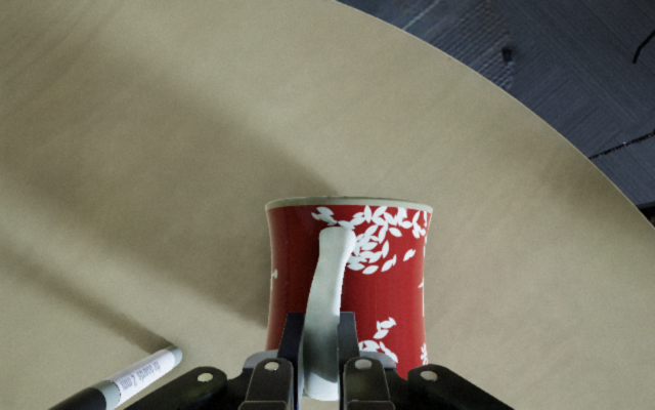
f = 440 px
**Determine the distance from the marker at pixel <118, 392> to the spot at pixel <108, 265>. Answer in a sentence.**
The distance from the marker at pixel <118, 392> to the spot at pixel <108, 265> is 4.6 in.

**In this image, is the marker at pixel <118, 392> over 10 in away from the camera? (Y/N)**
N

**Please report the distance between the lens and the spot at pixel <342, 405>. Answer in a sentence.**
The z-distance from the camera to the spot at pixel <342, 405> is 5.6 in.

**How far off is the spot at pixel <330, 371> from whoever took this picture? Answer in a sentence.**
The picture puts the spot at pixel <330, 371> at a depth of 6.3 in.

